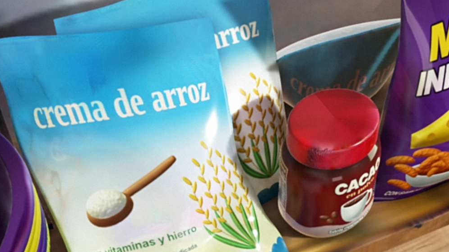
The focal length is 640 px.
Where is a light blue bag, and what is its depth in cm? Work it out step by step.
Position in the image: (145, 213)
Edges: (38, 186), (232, 129)
Span in the image = √((232 - 38)² + (186 - 129)²) = 202 px
True span ≈ 15.4 cm
Depth = focal length × true span / span in the image = 640 × 15.4 / 202 = 48.8 cm
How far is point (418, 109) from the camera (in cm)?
50.6
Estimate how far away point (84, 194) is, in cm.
48.2
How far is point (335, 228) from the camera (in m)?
0.525
